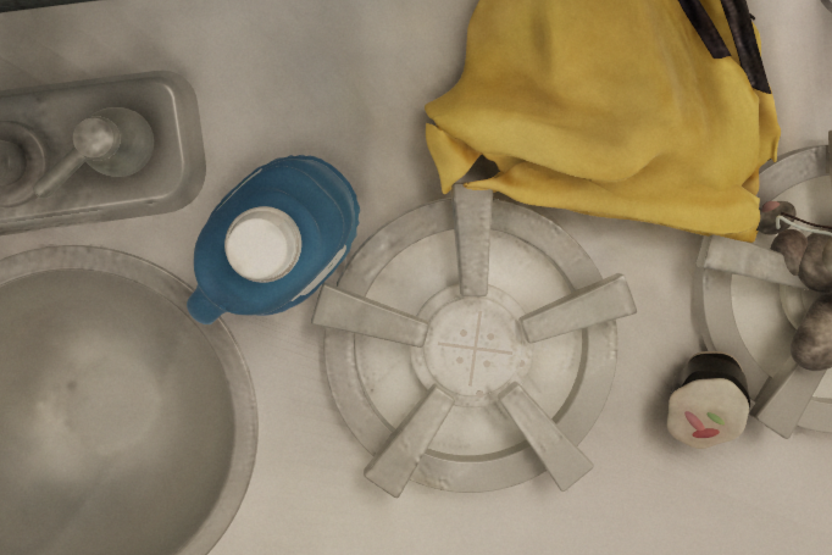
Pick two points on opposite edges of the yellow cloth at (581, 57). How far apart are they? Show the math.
True size: about 13.5 cm
Opposite edges: (467, 39), (770, 88)
Apparent size = sqrt((770 - 467)^2 + (88 - 39)^2) = 307 px
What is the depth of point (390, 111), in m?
0.416
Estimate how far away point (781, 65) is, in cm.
42.4
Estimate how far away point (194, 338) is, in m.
0.443
